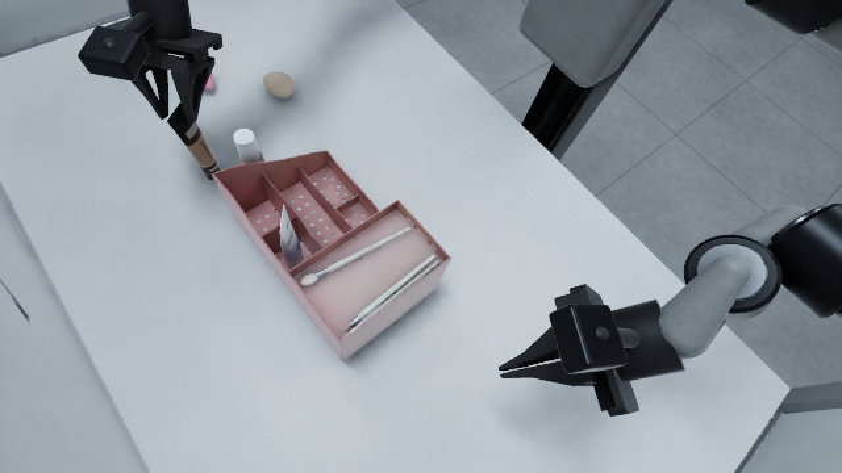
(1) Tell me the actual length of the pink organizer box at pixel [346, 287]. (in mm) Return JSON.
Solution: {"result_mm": 270}
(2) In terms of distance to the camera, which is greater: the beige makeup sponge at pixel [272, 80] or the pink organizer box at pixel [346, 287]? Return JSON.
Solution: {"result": "beige makeup sponge"}
